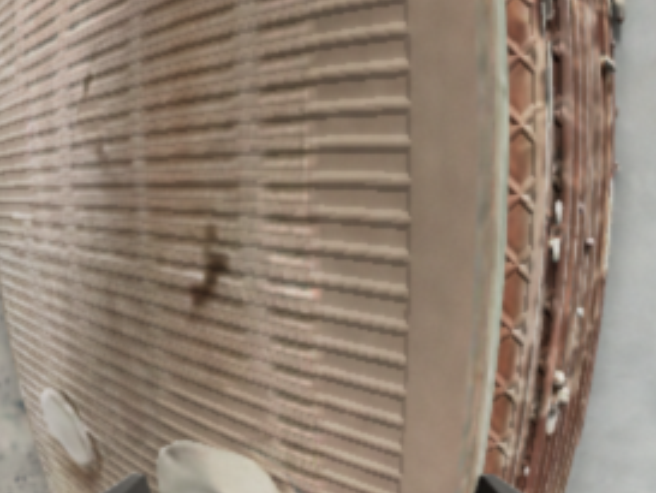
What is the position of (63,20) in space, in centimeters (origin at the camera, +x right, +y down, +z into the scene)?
(-9.5, -8.3, 15.7)

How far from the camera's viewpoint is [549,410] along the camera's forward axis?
17.7 centimetres

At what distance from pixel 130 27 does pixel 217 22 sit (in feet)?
0.125

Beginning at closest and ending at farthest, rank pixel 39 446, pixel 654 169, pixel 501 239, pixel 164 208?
pixel 501 239, pixel 164 208, pixel 654 169, pixel 39 446

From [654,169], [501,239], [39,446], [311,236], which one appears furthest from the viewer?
[39,446]

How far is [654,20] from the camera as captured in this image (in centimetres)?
17.8

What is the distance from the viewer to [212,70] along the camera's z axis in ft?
0.387

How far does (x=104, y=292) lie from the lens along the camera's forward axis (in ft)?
0.538

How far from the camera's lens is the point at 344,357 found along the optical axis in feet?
0.359

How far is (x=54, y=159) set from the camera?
0.172 meters

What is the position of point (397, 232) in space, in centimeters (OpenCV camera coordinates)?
(1.3, -0.3, 9.7)

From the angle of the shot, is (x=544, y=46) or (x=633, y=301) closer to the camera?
(x=544, y=46)

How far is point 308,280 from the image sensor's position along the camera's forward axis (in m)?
0.111

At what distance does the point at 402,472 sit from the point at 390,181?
63 millimetres

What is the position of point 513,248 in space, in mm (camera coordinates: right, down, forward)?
(57, 0, 152)

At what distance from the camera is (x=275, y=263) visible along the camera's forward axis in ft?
0.382

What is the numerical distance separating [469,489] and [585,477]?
18.4 centimetres

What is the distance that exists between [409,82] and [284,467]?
0.099 metres

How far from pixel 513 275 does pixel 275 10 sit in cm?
10.4

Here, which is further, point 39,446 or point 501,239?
point 39,446

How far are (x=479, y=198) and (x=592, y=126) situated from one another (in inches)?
4.52

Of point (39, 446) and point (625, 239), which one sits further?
point (39, 446)

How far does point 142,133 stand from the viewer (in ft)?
0.450
